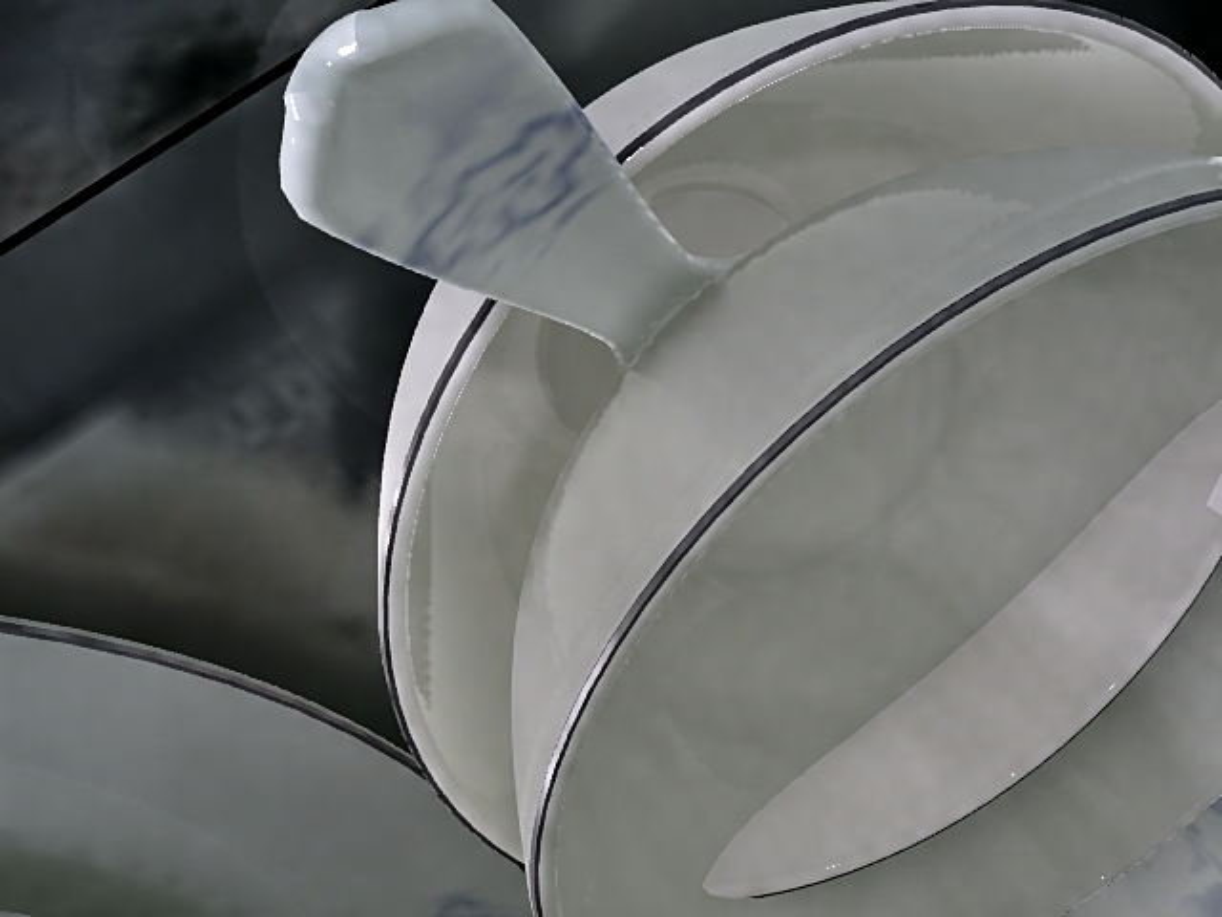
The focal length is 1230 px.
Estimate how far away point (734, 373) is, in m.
0.105
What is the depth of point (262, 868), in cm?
19.1
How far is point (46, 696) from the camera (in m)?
0.156
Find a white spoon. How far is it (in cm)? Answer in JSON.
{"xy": [447, 117], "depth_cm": 6.7}
